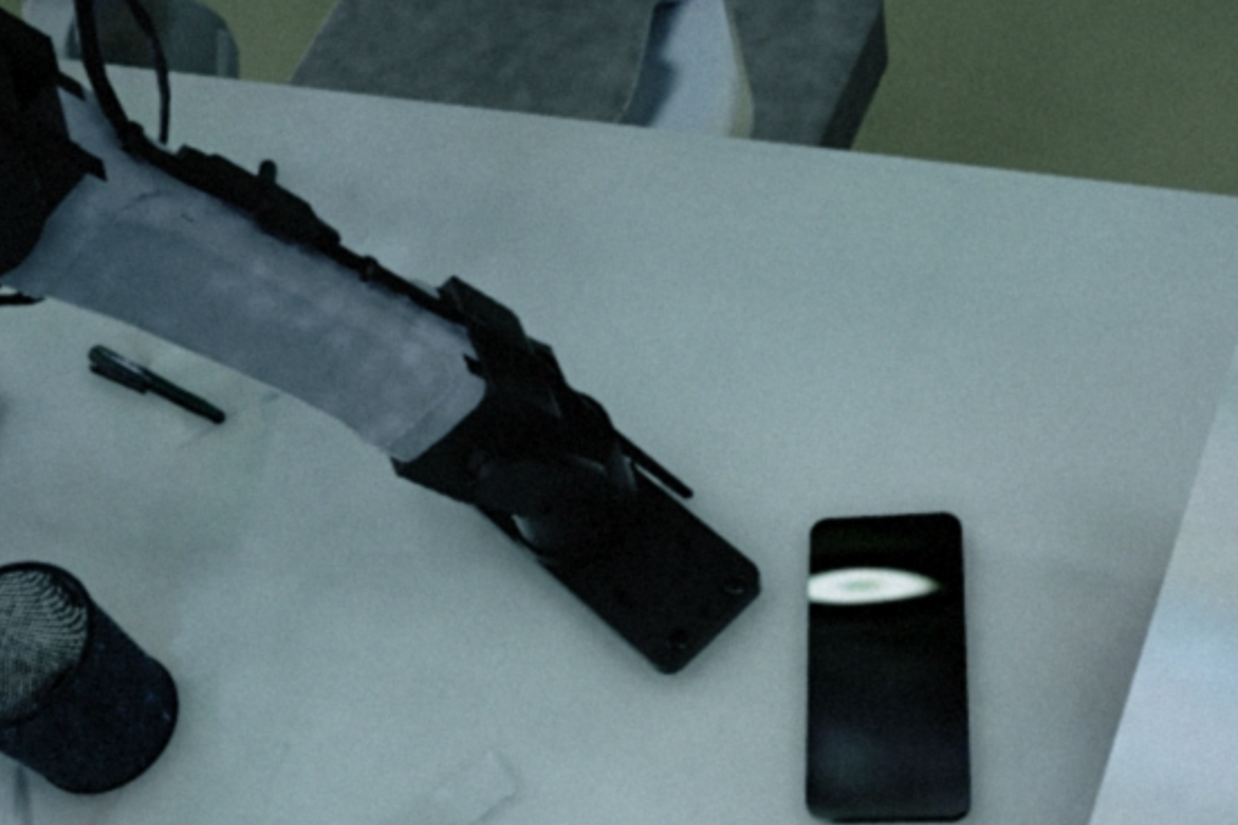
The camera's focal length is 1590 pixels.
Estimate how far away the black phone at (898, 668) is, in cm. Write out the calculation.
Actual size ≈ 7.4 cm
Edge pixels: (807, 668), (966, 668)
Size in pixels = 966 - 807 = 159 px
Depth = focal length * actual size / size in pixels = 1590 * 7.4 / 159 = 74.0 cm
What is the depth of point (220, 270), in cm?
55.8
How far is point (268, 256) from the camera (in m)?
0.57
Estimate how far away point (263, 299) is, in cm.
57.6
